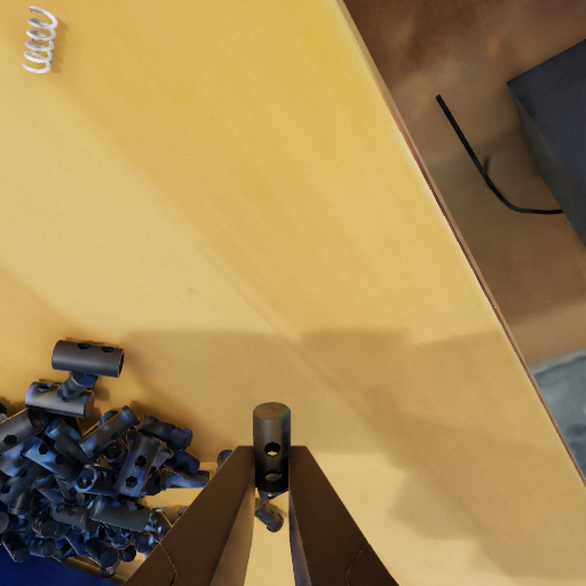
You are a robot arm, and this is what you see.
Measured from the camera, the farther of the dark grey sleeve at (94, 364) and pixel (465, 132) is pixel (465, 132).
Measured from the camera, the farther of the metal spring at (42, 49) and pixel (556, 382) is pixel (556, 382).
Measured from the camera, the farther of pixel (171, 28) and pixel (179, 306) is pixel (179, 306).
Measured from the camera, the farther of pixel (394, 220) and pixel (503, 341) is pixel (503, 341).
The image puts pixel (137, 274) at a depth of 13.7 centimetres.
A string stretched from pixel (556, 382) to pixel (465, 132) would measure 49.4 centimetres.
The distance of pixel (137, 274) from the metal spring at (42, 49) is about 5.7 centimetres.
